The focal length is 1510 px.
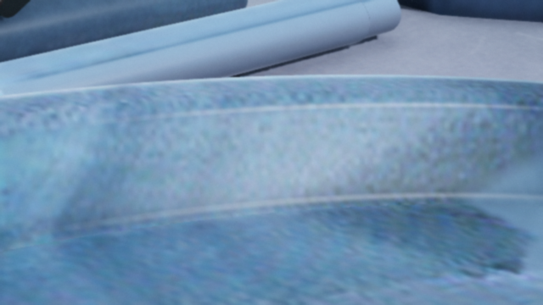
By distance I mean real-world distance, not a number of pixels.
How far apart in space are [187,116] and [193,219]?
2.0 cm

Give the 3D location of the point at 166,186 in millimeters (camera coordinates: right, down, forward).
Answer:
(-20, 6, 284)

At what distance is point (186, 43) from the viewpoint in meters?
0.573

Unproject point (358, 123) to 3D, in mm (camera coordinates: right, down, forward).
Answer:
(17, -6, 303)

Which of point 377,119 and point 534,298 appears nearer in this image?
point 534,298

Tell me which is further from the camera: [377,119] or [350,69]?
[350,69]

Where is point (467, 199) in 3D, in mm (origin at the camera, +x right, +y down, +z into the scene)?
(40, 10, 309)

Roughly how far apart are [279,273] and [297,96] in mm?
45

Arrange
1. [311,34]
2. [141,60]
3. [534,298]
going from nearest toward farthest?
[534,298] → [141,60] → [311,34]

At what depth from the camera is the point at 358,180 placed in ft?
0.993

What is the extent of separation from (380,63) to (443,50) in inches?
1.35

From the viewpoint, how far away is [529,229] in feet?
0.984

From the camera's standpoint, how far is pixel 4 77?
0.526 m

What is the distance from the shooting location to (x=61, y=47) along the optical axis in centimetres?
60.2

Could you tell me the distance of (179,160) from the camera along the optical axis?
11.24 inches

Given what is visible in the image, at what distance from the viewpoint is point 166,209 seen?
284 mm

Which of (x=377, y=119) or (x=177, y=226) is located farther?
(x=377, y=119)

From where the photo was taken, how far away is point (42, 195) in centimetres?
27.1

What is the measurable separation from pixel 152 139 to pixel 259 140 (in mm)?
23

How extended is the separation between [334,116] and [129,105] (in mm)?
43

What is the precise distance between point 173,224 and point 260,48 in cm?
31.6

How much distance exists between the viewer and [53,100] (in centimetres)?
27.9

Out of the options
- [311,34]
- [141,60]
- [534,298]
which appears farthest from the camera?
[311,34]
